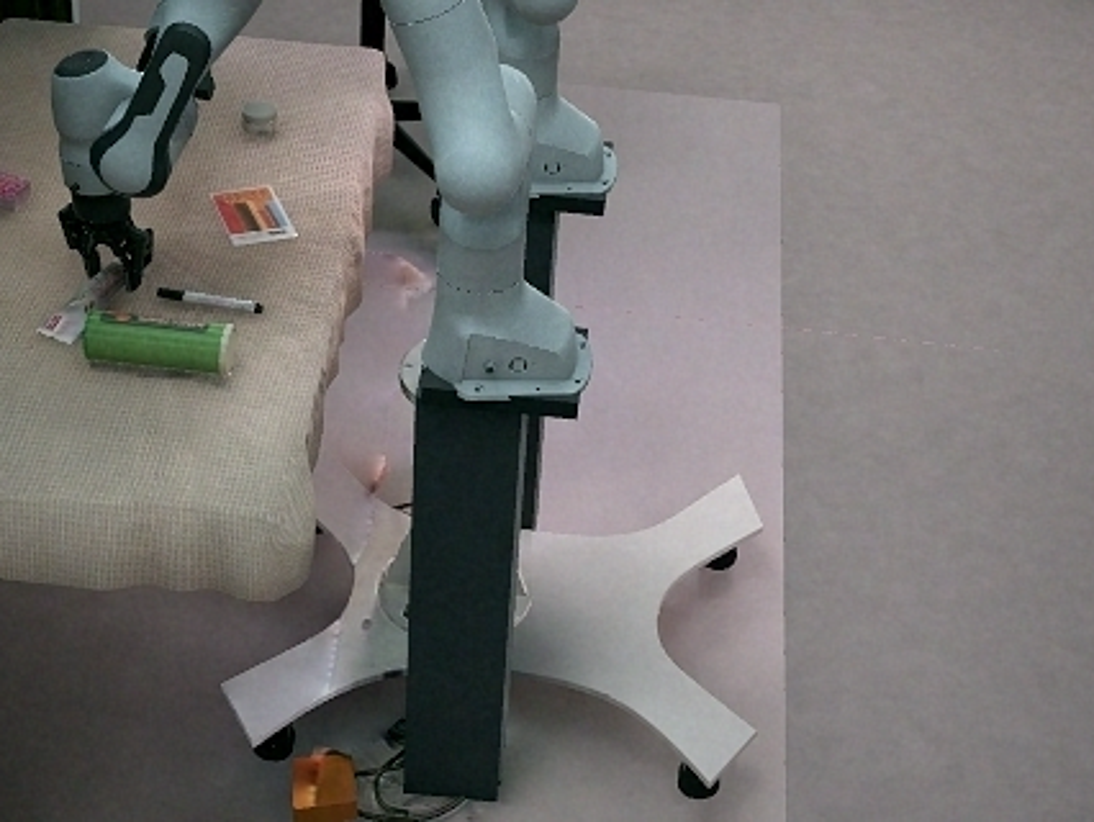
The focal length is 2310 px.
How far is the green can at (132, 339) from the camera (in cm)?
295.5
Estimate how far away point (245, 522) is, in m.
2.796
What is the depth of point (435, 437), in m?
3.046
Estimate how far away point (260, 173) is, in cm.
340.8
